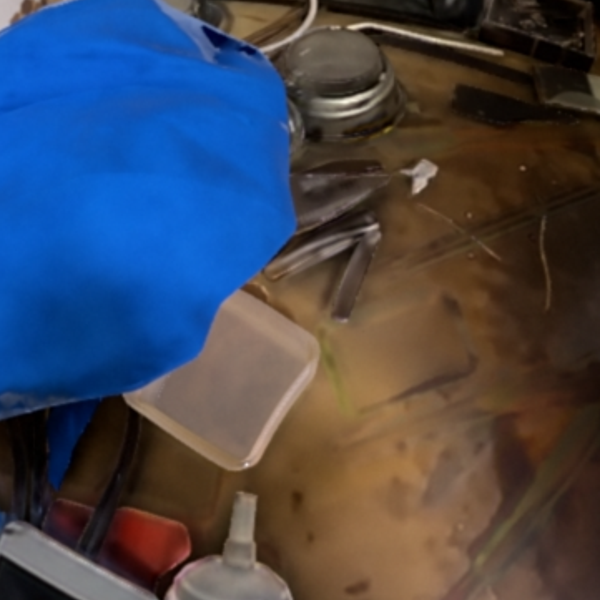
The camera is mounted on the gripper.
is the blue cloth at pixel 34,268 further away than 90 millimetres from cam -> yes
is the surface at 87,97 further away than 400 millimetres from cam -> no
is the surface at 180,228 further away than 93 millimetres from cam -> yes
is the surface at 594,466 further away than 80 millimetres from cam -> yes
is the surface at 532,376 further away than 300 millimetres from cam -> no
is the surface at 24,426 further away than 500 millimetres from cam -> no
